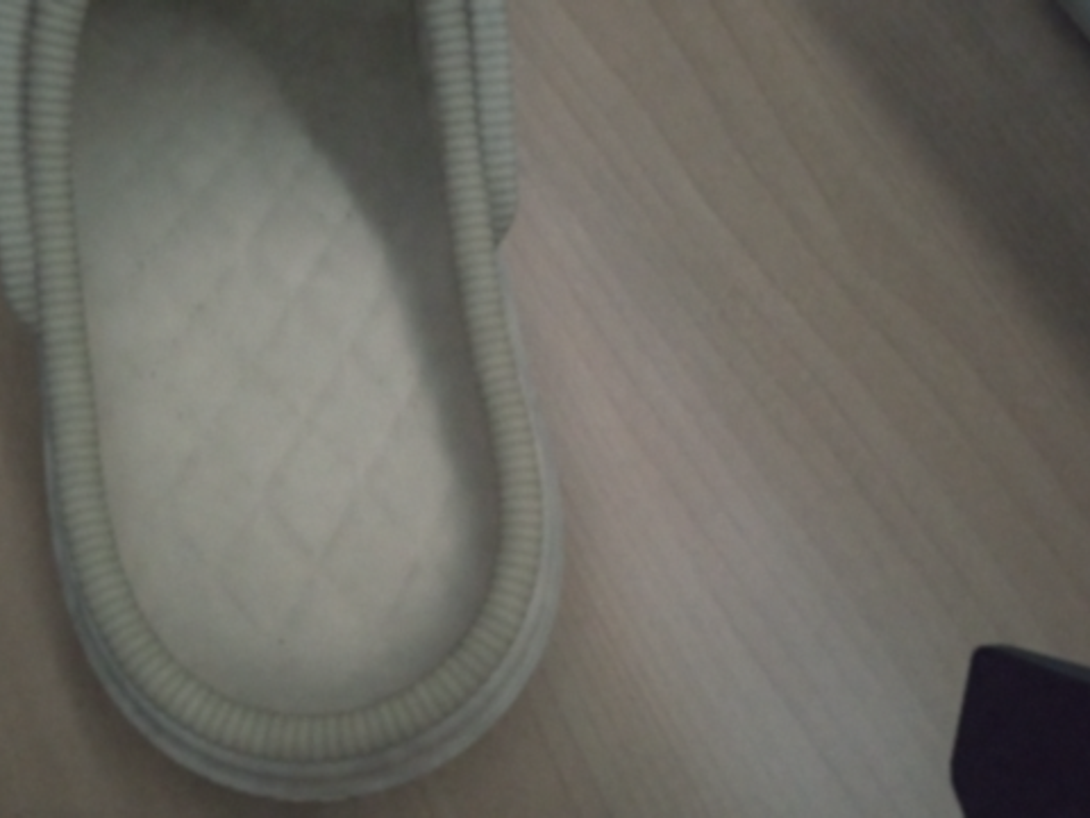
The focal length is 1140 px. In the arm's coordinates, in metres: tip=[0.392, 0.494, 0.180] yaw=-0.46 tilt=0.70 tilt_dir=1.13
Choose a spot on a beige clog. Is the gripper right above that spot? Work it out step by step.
Beige clog: at (230, 332)
Going straight down, the gripper lands at: (408, 758)
Gap right in the image ~ -0.034 m
Gap up in the image ~ 0.077 m
Image right, in the arm's axes = (cos(yaw), sin(yaw)) = (cos(-0.46), sin(-0.46)) = (0.896, -0.444)
Image up, in the arm's axes = (-sin(yaw), cos(yaw)) = (0.444, 0.896)
Move = gap right * image right + gap up * image up = -0.034 * (0.896, -0.444) + 0.077 * (0.444, 0.896) = (0.004, 0.084) m
Target = tip + move = (0.392, 0.494) + (0.004, 0.084) = (0.396, 0.578) m
Length of the move = sqrt(0.004**2 + 0.084**2) = 0.084 m
Lined up (within 0.02 m)? 0.084 >= 0.02, so no
